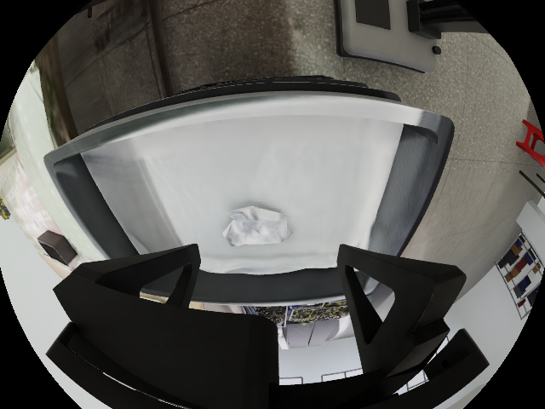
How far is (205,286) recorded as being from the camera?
304 millimetres

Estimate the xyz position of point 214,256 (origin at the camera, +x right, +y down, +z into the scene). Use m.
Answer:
(-0.110, 0.097, 0.343)

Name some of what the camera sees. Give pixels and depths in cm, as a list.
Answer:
- dark bin [63, 248]: 36.7 cm
- crumpled white sheet [256, 232]: 28.5 cm

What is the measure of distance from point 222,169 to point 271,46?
79.0 cm

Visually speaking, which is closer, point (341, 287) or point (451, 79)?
point (341, 287)

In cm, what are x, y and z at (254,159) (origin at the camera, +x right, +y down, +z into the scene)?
(-2.2, -5.3, 22.4)

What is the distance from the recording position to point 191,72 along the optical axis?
0.718 metres

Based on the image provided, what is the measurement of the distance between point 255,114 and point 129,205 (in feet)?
0.874

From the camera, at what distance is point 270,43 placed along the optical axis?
2.134 feet

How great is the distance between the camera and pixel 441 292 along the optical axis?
0.124ft

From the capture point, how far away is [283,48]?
66.3 centimetres

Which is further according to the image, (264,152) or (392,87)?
(392,87)

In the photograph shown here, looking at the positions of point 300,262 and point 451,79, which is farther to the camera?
point 451,79

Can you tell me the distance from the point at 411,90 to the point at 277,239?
109.3 cm

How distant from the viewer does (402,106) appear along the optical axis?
0.336 ft

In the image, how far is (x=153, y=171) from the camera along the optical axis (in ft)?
0.759

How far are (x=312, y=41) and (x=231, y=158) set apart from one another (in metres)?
0.827

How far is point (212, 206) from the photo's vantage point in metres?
0.269
